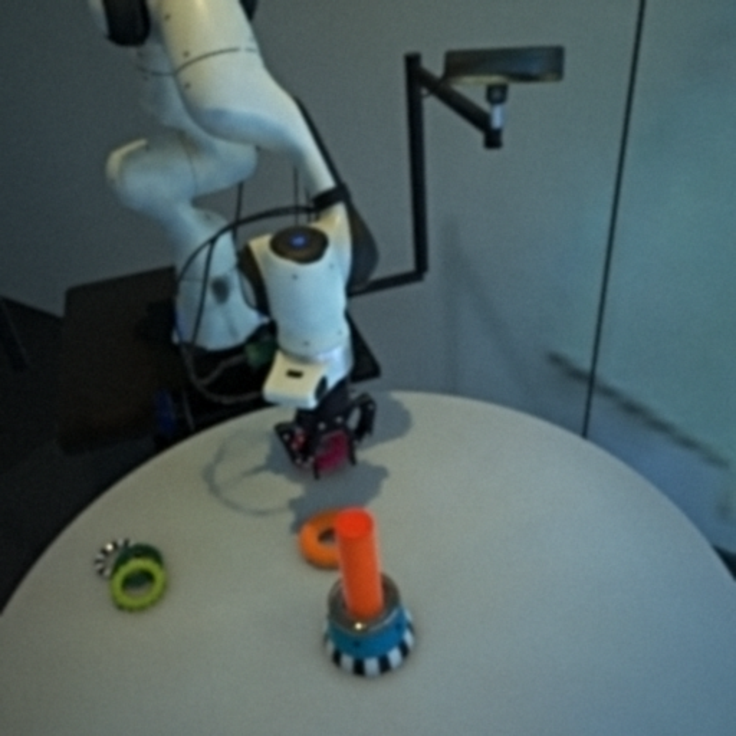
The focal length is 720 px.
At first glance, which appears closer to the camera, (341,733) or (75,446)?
(341,733)

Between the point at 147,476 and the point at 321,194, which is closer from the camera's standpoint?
the point at 321,194

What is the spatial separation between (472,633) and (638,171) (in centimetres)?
121.1

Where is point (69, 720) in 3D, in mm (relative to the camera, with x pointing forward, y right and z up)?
(792, -326, -386)

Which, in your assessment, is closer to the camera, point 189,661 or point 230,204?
point 189,661

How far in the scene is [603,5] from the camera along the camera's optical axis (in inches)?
59.35

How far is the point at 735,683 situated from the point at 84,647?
28.96 inches

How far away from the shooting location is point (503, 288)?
2.02m

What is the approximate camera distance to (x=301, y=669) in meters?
0.82

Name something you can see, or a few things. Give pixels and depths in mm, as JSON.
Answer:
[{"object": "toy", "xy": [361, 581], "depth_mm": 761}, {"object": "orange ring", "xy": [327, 557], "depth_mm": 922}]

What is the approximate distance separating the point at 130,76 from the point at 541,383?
1.66m

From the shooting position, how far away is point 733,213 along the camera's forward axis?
5.195 ft

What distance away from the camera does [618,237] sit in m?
1.76

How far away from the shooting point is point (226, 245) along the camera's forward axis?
1302 mm

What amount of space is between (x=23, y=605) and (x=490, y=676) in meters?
0.59

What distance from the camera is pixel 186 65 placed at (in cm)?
84.9

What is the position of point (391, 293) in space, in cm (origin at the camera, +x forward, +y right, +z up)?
(226.1, 7.4, 23.1)

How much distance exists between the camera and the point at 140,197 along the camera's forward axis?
1.18 metres
